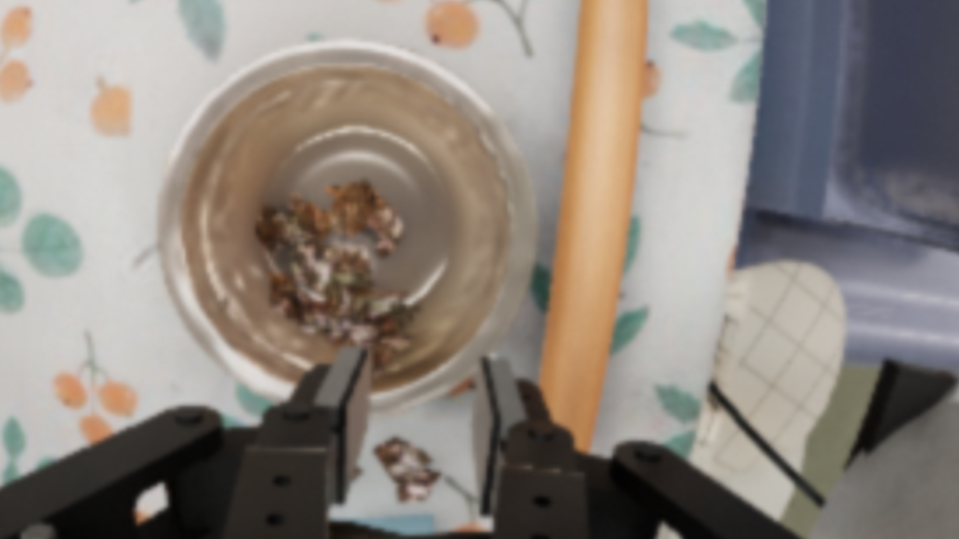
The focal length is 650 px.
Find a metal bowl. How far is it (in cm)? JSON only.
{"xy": [288, 138], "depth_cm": 24.6}
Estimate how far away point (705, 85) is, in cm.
24.1
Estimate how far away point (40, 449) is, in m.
0.300
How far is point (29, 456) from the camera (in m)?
0.302
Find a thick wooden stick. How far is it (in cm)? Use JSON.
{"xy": [603, 64], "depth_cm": 21.9}
